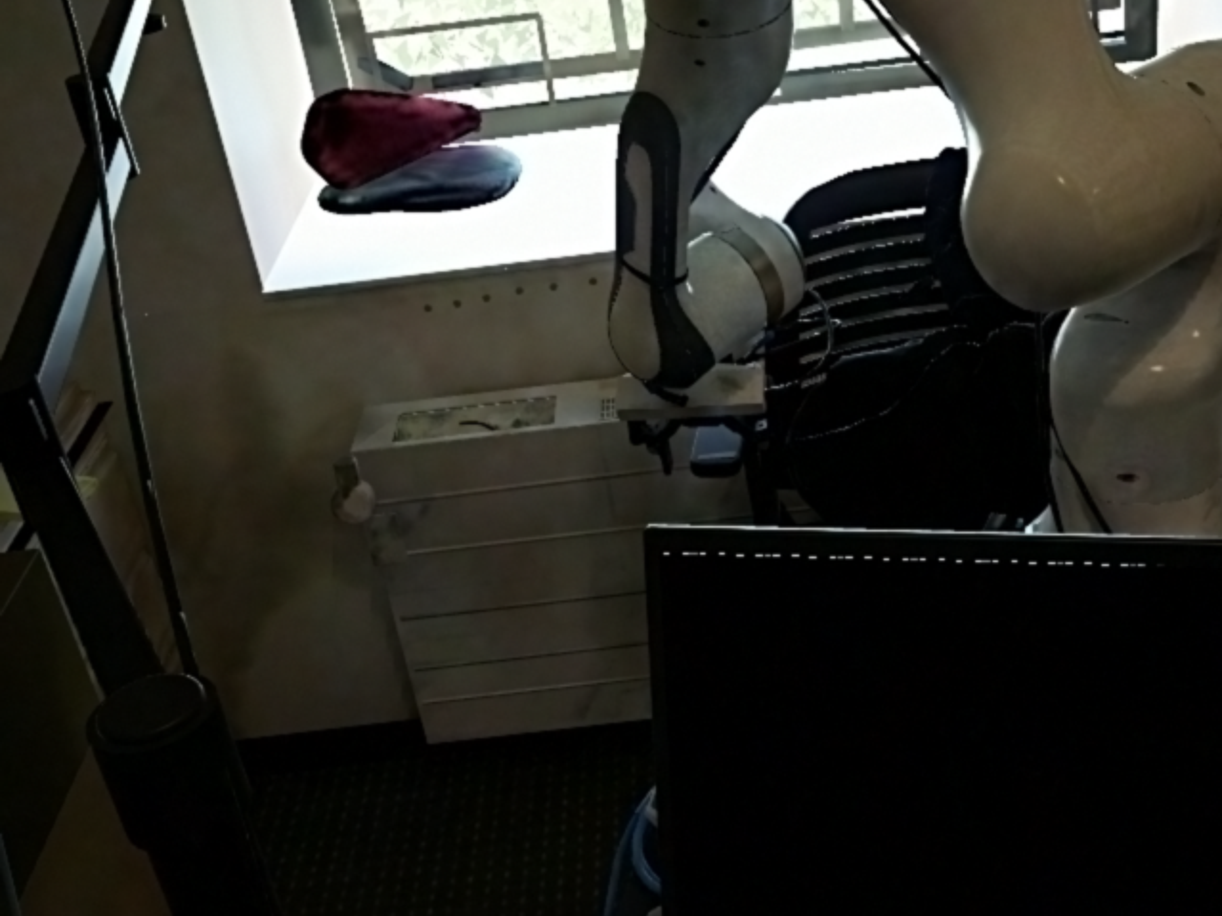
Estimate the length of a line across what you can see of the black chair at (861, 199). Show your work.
Real size: about 7.5 cm
Opposite edges: (855, 170), (870, 240)
Size in pixels = sqrt((870 - 855)^2 + (240 - 170)^2) = 72 px
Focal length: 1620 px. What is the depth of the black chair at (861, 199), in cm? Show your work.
Depth = focal length * real size / size in pixels = 1620 * 7.5 / 72 = 168.8 cm
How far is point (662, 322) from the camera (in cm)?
128.6
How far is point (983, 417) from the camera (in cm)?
169.0
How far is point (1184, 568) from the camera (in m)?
0.66
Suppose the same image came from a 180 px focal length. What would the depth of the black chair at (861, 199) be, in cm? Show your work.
Depth = focal length * real size / size in pixels = 180 * 7.5 / 72 = 18.8 cm
